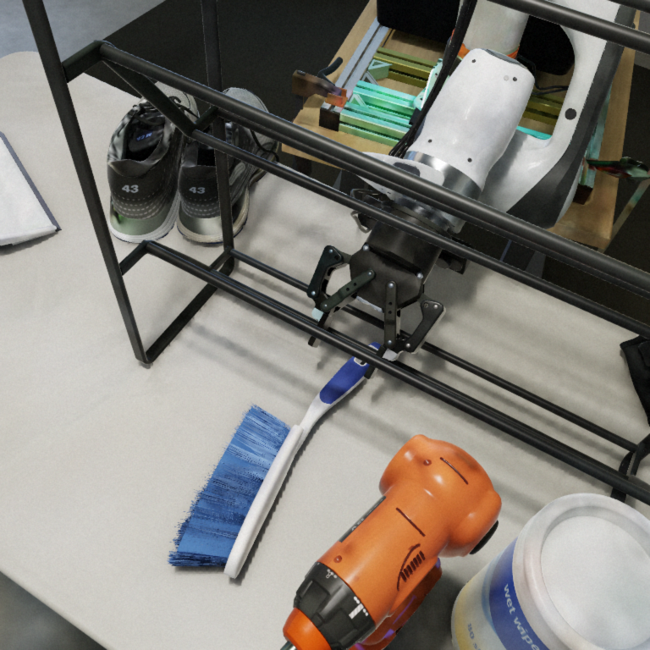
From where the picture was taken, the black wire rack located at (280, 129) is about 39 cm away.
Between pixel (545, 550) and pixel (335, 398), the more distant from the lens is pixel (335, 398).
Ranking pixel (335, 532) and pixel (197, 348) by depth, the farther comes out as pixel (197, 348).
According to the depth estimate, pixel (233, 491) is 59 cm from the camera.
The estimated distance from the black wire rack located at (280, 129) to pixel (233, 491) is 35 cm.
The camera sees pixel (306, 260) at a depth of 82 cm.
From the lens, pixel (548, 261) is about 202 cm away.
